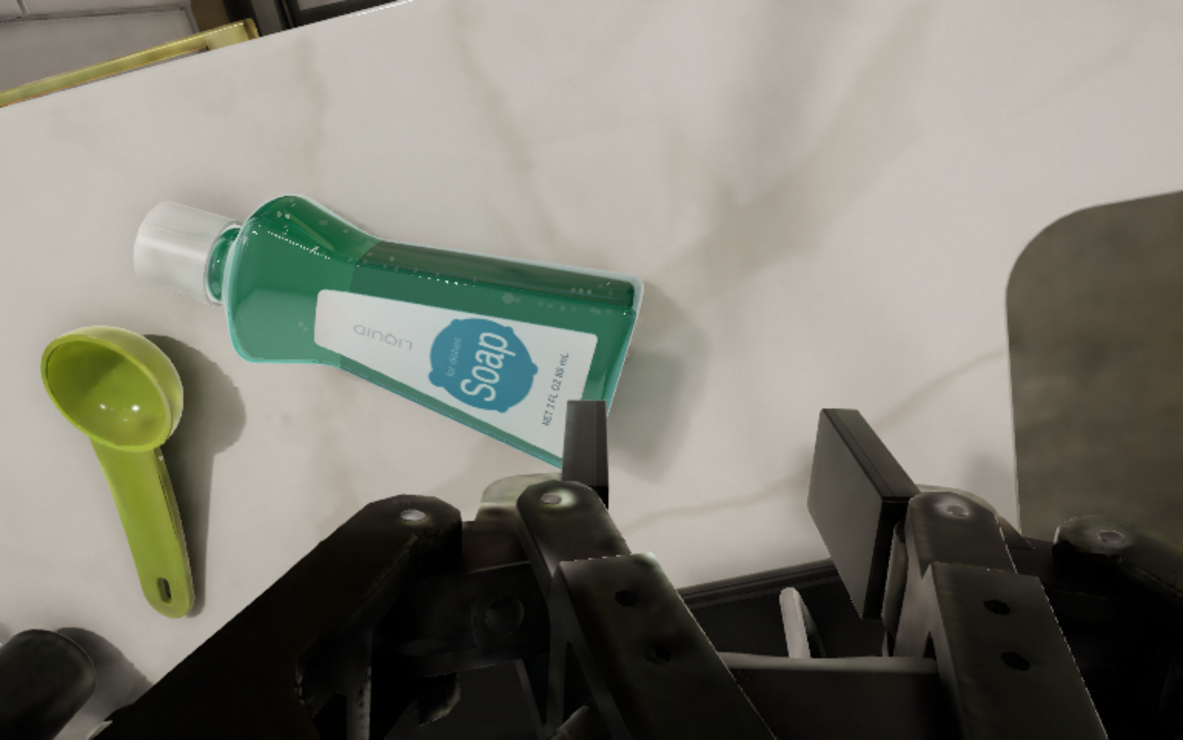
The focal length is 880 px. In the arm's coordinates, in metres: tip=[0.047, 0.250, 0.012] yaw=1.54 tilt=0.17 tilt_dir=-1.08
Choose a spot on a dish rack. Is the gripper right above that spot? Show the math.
Dish rack: pixel (800, 645)
Going straight down, the gripper lands at: (711, 315)
Error right in the image: about 0.029 m
Error up in the image: about -0.066 m
Image right, in the arm's axes = (cos(yaw), sin(yaw)) = (cos(1.54), sin(1.54)) = (0.031, 1.000)
Image up, in the arm's axes = (-sin(yaw), cos(yaw)) = (-1.000, 0.031)
Move = error right * image right + error up * image up = 0.029 * (0.031, 1.000) + (-0.066) * (-1.000, 0.031) = (0.067, 0.027) m
New position = tip + move = (0.047, 0.250) + (0.067, 0.027) = (0.114, 0.277) m
Length of the move = sqrt(0.067^2 + 0.027^2) = 0.072 m
Lined up (within 0.02 m)? 0.072 >= 0.02, so no
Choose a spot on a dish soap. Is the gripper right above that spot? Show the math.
Dish soap: pixel (529, 338)
Going straight down, the gripper lands at: (711, 315)
Error right in the image: about -0.043 m
Error up in the image: about 0.003 m
Image right, in the arm's axes = (cos(yaw), sin(yaw)) = (cos(1.54), sin(1.54)) = (0.031, 1.000)
Image up, in the arm's axes = (-sin(yaw), cos(yaw)) = (-1.000, 0.031)
Move = error right * image right + error up * image up = -0.043 * (0.031, 1.000) + 0.003 * (-1.000, 0.031) = (-0.004, -0.043) m
New position = tip + move = (0.047, 0.250) + (-0.004, -0.043) = (0.043, 0.207) m
Length of the move = sqrt((-0.004)^2 + (-0.043)^2) = 0.043 m
Lined up (within 0.02 m)? 0.043 >= 0.02, so no
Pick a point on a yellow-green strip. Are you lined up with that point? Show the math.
Yellow-green strip: pixel (50, 84)
Going straight down, the gripper lands at: (711, 315)
Error right in the image: about -0.295 m
Error up in the image: about 0.030 m
Image right, in the arm's axes = (cos(yaw), sin(yaw)) = (cos(1.54), sin(1.54)) = (0.031, 1.000)
Image up, in the arm's axes = (-sin(yaw), cos(yaw)) = (-1.000, 0.031)
Move = error right * image right + error up * image up = -0.295 * (0.031, 1.000) + 0.030 * (-1.000, 0.031) = (-0.039, -0.294) m
New position = tip + move = (0.047, 0.250) + (-0.039, -0.294) = (0.008, -0.044) m
Length of the move = sqrt((-0.039)^2 + (-0.294)^2) = 0.297 m
Lined up (within 0.02 m)? 0.297 >= 0.02, so no
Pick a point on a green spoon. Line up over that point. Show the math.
Green spoon: pixel (136, 403)
Going straight down, the gripper lands at: (711, 315)
Error right in the image: about -0.173 m
Error up in the image: about -0.043 m
Image right, in the arm's axes = (cos(yaw), sin(yaw)) = (cos(1.54), sin(1.54)) = (0.031, 1.000)
Image up, in the arm's axes = (-sin(yaw), cos(yaw)) = (-1.000, 0.031)
Move = error right * image right + error up * image up = -0.173 * (0.031, 1.000) + (-0.043) * (-1.000, 0.031) = (0.038, -0.174) m
New position = tip + move = (0.047, 0.250) + (0.038, -0.174) = (0.085, 0.076) m
Length of the move = sqrt(0.038^2 + (-0.174)^2) = 0.178 m
Already lined up (within 0.02 m)? 0.178 >= 0.02, so no
